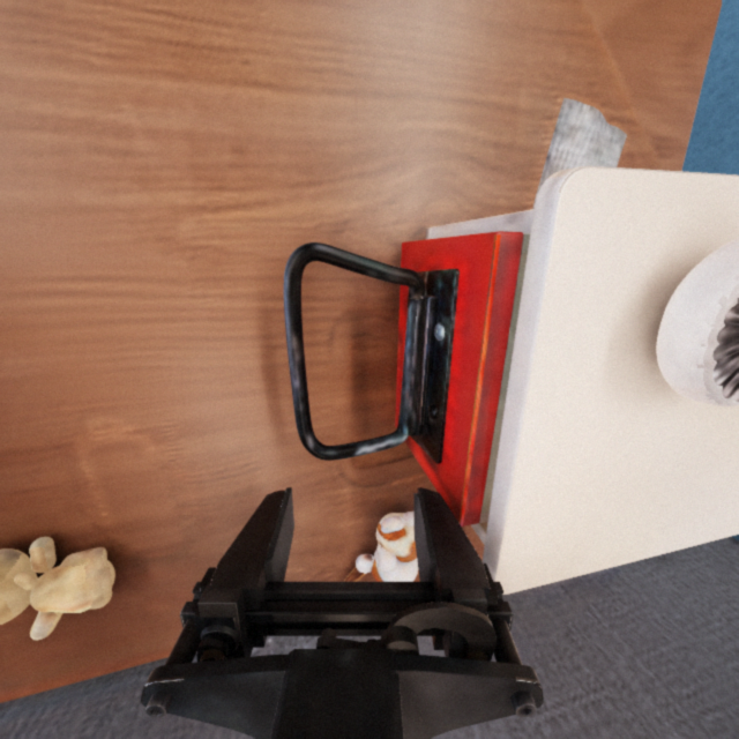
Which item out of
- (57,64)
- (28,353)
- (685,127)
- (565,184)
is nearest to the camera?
(565,184)

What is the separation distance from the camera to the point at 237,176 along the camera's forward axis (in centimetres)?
15.0

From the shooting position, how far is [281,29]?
0.137 m

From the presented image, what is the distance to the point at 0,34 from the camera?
0.392 ft

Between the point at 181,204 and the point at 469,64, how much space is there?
0.153m

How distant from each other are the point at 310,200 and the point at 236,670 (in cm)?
17.7

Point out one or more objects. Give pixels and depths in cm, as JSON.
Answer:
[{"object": "pale yellow plush toy", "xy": [75, 589], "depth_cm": 17.4}]

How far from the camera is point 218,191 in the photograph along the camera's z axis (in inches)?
5.92

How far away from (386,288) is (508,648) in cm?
15.7

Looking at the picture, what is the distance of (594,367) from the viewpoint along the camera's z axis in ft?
0.339

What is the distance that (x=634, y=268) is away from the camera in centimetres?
9.4

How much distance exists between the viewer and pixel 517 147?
0.176 meters

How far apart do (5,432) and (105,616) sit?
0.136 meters

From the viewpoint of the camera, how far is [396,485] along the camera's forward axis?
0.230 meters

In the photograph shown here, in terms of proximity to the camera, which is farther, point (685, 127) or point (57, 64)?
point (685, 127)

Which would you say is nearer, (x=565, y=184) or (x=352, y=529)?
(x=565, y=184)

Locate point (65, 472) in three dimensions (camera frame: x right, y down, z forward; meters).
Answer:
(-0.163, 0.055, 0.174)

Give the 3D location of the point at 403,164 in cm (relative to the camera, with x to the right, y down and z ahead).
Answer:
(1.7, -10.4, 16.5)
